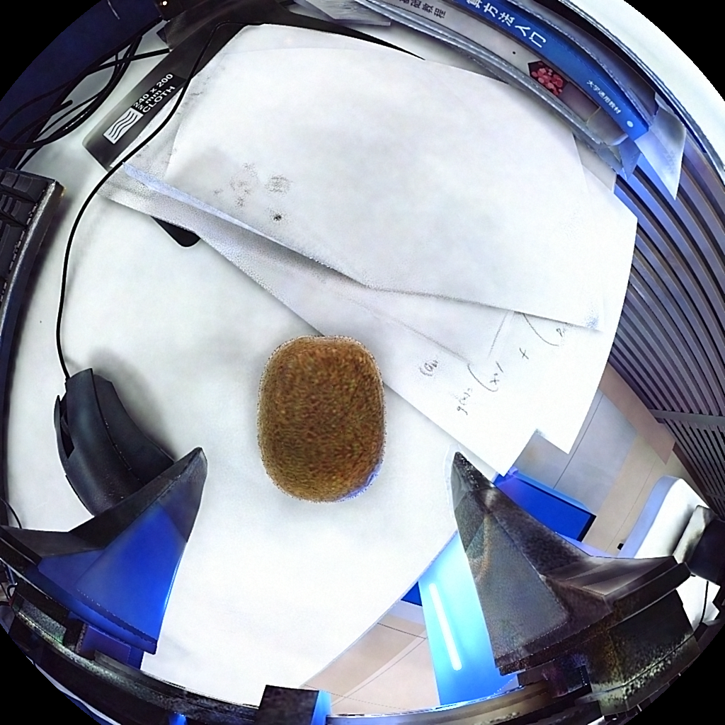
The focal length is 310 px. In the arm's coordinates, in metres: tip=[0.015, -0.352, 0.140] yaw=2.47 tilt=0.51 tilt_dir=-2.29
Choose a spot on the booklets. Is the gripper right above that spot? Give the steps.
Booklets: at (447, 37)
Spot straight below the gripper: (328, 436)
Offset right in the picture ≈ 0.085 m
Offset up in the picture ≈ 0.314 m
Picture right, in the arm's axes = (cos(yaw), sin(yaw)) = (cos(2.47), sin(2.47)) = (-0.783, 0.622)
Picture up, in the arm's axes = (-sin(yaw), cos(yaw)) = (-0.622, -0.783)
Move = offset right × picture right + offset up × picture up = 0.085 × (-0.783, 0.622) + 0.314 × (-0.622, -0.783) = (-0.262, -0.193) m
New position = tip + move = (0.015, -0.352) + (-0.262, -0.193) = (-0.247, -0.545) m
Distance to move = √((-0.262)² + (-0.193)²) = 0.325 m
Lined up (within 0.02 m)? 0.325 ≥ 0.02, so no
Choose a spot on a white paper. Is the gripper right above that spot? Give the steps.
White paper: at (518, 226)
Spot straight below the gripper: (328, 436)
Offset right in the picture ≈ 0.110 m
Offset up in the picture ≈ 0.121 m
Picture right, in the arm's axes = (cos(yaw), sin(yaw)) = (cos(2.47), sin(2.47)) = (-0.783, 0.622)
Picture up, in the arm's axes = (-sin(yaw), cos(yaw)) = (-0.622, -0.783)
Move = offset right × picture right + offset up × picture up = 0.110 × (-0.783, 0.622) + 0.121 × (-0.622, -0.783) = (-0.161, -0.026) m
New position = tip + move = (0.015, -0.352) + (-0.161, -0.026) = (-0.146, -0.378) m
Distance to move = √((-0.161)² + (-0.026)²) = 0.163 m
Lined up (within 0.02 m)? 0.163 ≥ 0.02, so no
